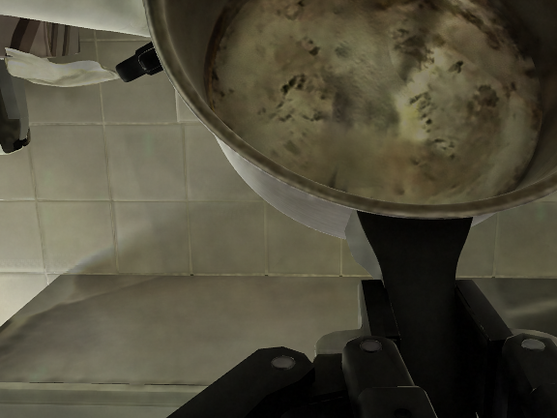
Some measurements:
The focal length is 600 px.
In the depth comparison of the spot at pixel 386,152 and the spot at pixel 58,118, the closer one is the spot at pixel 386,152.
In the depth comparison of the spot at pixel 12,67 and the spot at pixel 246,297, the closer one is the spot at pixel 12,67.
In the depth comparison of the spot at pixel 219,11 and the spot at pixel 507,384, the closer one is the spot at pixel 507,384.
